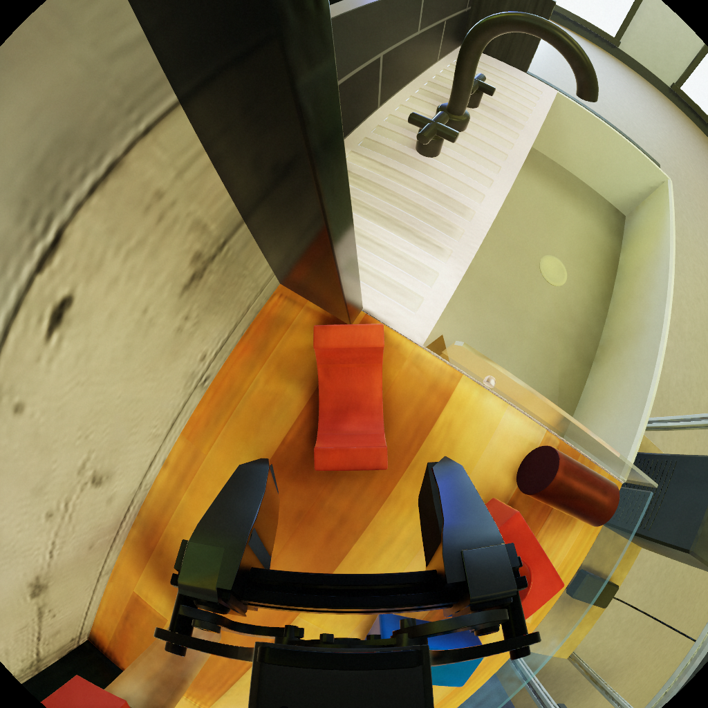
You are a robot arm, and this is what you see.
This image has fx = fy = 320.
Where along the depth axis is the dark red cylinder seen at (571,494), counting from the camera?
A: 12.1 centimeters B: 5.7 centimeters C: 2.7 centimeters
A
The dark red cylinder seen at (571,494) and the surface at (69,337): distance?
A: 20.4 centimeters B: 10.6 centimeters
A
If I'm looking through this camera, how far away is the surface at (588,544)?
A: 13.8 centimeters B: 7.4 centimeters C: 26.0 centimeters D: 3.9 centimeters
A
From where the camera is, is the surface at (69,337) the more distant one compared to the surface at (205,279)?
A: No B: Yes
A
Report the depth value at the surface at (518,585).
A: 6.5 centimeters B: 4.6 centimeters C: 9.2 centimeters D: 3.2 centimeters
A
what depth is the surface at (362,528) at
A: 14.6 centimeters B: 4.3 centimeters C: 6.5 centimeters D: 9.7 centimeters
A
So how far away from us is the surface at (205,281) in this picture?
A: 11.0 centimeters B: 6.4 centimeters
A
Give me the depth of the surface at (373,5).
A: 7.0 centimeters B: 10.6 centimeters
B
